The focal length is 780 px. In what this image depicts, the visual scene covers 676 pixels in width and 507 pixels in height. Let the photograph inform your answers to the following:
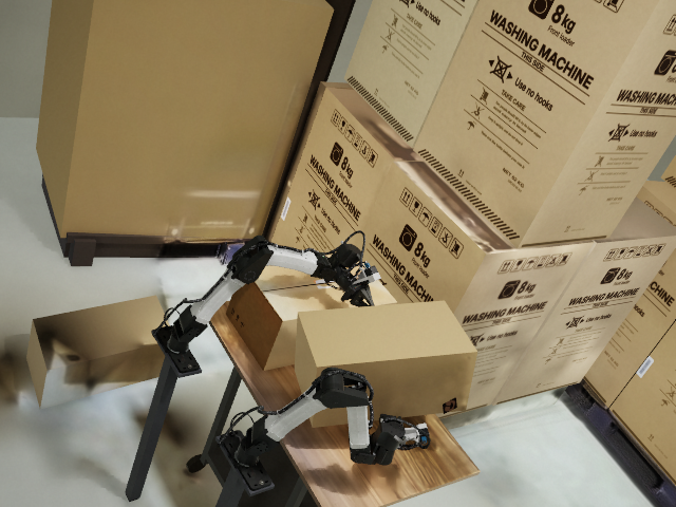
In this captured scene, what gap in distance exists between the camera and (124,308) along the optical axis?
333.9 centimetres

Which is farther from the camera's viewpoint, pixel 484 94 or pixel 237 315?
pixel 484 94

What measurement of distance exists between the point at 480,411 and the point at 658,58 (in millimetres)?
1876

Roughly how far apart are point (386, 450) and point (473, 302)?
3.296 ft

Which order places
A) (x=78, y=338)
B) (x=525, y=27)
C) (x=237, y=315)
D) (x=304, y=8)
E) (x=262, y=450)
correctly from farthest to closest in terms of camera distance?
(x=304, y=8) → (x=78, y=338) → (x=525, y=27) → (x=237, y=315) → (x=262, y=450)

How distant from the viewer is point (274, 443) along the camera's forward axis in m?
2.123

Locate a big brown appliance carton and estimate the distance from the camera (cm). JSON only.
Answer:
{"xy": [310, 218], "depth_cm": 376.8}

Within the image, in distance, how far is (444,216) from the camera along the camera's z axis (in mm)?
2988

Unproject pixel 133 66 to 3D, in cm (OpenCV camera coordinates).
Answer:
(-86.8, -79.7, 329.4)

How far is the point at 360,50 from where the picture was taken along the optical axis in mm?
3648

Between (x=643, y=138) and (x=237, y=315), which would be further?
(x=643, y=138)

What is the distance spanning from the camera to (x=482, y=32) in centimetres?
300.4

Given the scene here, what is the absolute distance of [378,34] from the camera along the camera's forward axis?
3531mm

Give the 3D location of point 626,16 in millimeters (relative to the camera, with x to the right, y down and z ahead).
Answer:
(938, -770, 2517)

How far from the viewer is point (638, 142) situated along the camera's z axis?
9.588ft

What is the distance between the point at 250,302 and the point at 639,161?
1619 millimetres

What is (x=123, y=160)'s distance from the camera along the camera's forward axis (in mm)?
3560

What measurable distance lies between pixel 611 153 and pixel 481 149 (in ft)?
1.592
